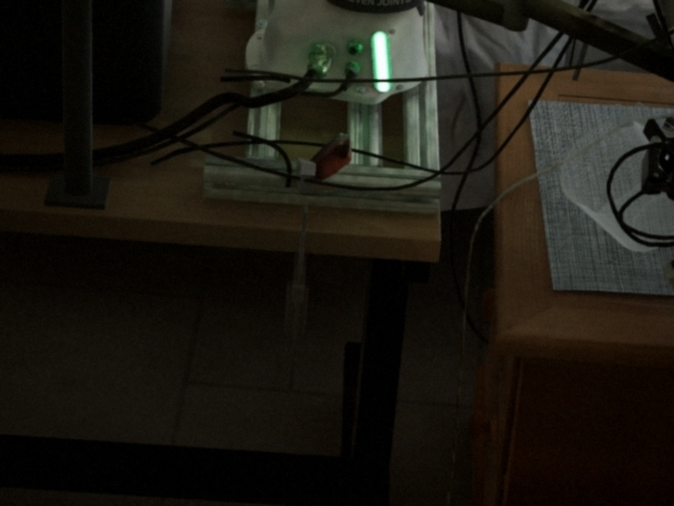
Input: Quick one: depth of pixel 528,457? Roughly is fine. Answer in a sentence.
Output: I'd estimate 2.7 m.
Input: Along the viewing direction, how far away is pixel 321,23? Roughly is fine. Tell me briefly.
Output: Roughly 2.7 m from the viewpoint.
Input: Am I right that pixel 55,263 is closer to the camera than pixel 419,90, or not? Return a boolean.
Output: False
